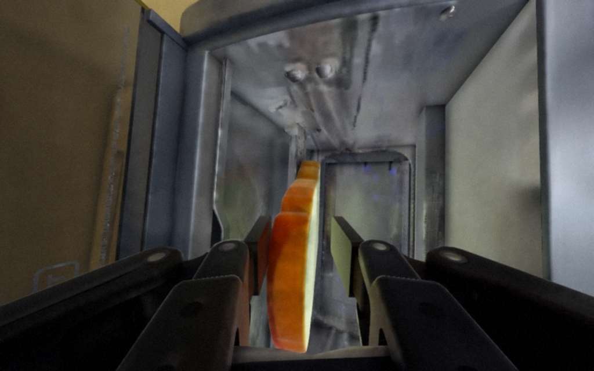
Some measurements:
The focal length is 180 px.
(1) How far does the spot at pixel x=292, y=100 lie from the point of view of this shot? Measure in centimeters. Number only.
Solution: 14.4
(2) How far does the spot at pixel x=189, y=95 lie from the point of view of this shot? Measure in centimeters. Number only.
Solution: 9.9
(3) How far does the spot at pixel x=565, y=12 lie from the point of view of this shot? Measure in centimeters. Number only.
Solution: 6.0
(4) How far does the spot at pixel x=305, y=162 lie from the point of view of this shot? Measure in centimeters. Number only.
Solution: 19.0
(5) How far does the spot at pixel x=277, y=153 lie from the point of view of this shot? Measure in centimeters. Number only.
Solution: 20.2
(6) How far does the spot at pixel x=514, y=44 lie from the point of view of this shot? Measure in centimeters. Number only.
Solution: 7.2
